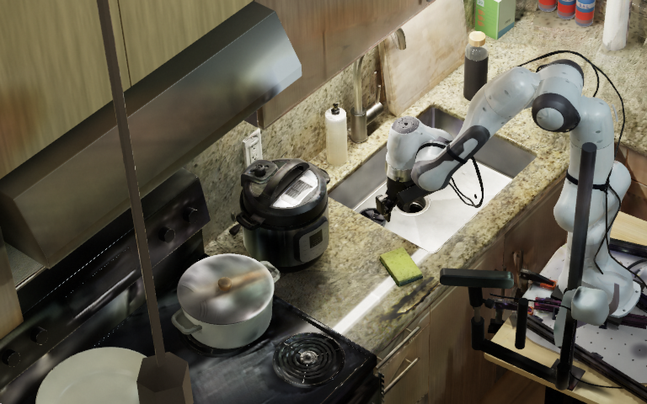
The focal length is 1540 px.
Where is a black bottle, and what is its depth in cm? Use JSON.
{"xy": [473, 68], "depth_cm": 459.9}
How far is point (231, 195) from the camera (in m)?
4.26
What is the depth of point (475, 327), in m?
3.74
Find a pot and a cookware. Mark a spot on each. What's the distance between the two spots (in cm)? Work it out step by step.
Pot: pixel (211, 337), depth ~ 386.3 cm
Cookware: pixel (290, 192), depth ~ 406.0 cm
Offset in the image plane ~ 41.5 cm
Depth offset = 406.0 - 386.3 = 19.7 cm
Total distance = sqrt(offset in the image plane**2 + depth offset**2) = sqrt(41.5**2 + 19.7**2) = 45.9 cm
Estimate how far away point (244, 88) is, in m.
3.36
